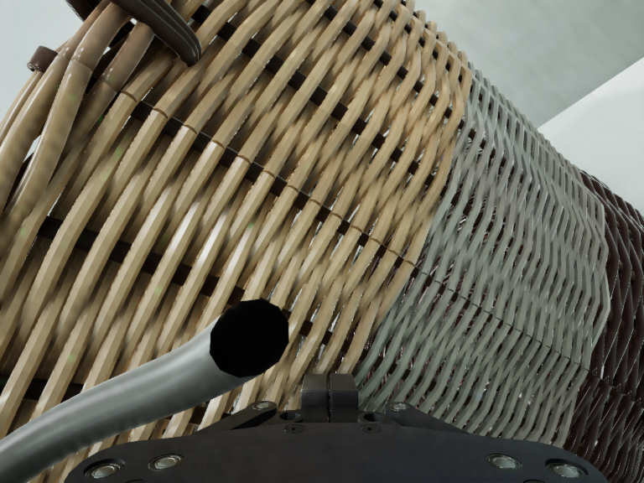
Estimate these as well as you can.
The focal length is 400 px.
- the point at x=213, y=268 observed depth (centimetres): 12
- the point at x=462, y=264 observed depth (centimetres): 17
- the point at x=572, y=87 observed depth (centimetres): 51
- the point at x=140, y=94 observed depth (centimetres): 11
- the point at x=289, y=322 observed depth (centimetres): 13
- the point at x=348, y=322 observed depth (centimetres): 14
